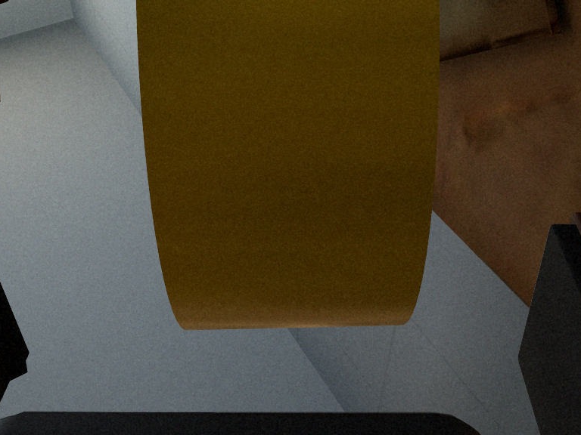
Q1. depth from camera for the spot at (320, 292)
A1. 145 mm

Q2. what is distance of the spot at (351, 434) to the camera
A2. 34 mm

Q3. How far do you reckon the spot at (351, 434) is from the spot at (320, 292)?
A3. 111 mm

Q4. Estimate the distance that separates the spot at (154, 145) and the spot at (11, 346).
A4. 36 mm

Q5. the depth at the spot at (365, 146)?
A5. 125 mm

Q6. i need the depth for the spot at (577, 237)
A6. 101 mm

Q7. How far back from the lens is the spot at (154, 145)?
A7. 125 mm

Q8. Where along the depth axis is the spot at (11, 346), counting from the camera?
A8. 113 mm

